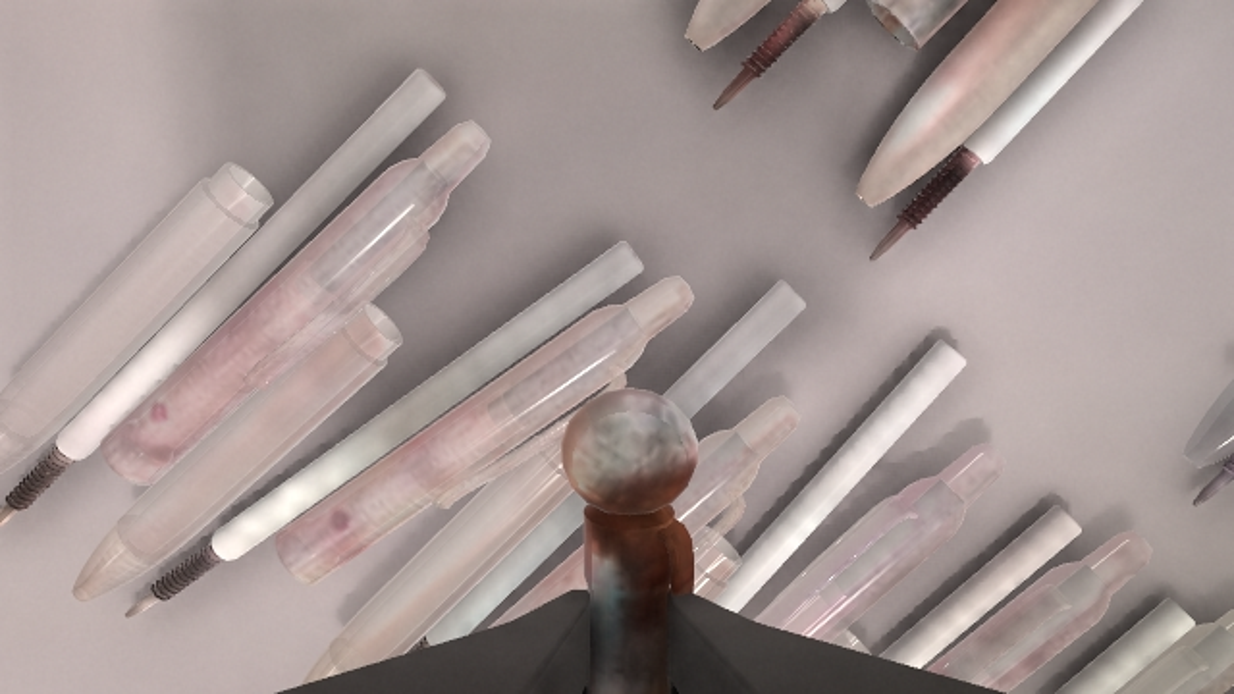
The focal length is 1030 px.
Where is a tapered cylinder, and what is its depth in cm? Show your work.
Pixel: (303, 409)
Edges: (75, 596), (389, 317)
Span in pixels = √((389 - 75)² + (596 - 317)²) = 420 px
True span ≈ 7.2 cm
Depth = focal length × true span / span in pixels = 1030 × 7.2 / 420 = 17.7 cm
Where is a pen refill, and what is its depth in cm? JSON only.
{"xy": [959, 619], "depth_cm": 17.8}
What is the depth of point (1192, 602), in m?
0.185
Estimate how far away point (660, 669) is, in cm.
13.5
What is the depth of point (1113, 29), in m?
0.156
